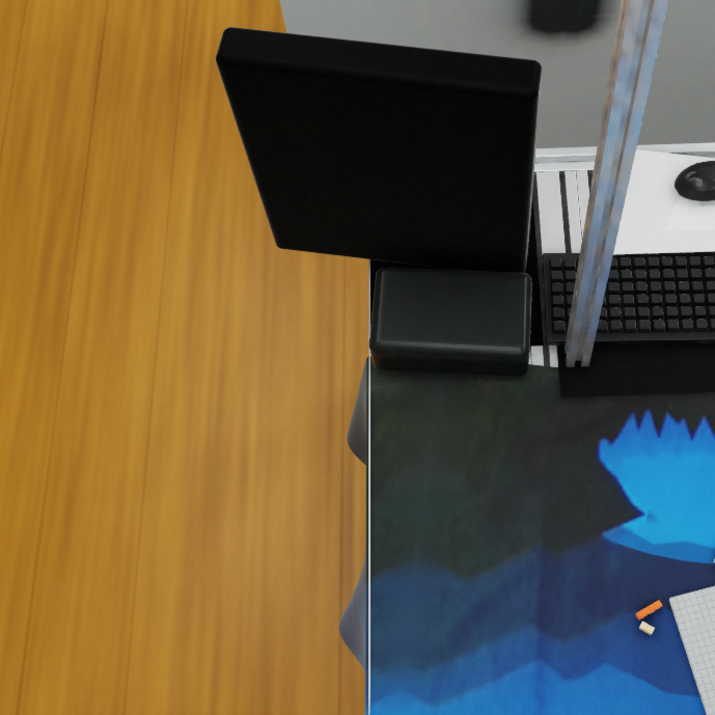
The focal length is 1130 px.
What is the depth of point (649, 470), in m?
1.40
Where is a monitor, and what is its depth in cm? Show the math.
Position in the image: (382, 117)
Edge pixels: (240, 137), (534, 168)
Span in the image = sqrt((534 - 240)**2 + (168 - 137)**2) = 296 px
True span ~ 33.8 cm
Depth = focal length * true span / span in the image = 1130 * 33.8 / 296 = 129.0 cm
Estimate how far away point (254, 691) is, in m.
2.01
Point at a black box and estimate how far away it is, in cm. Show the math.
Position in the image: (495, 330)
Edge pixels: (371, 318), (530, 325)
Span in the image = sqrt((530 - 371)**2 + (325 - 318)**2) = 159 px
True span ~ 19.7 cm
Depth = focal length * true span / span in the image = 1130 * 19.7 / 159 = 140.0 cm
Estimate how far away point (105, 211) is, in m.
2.44
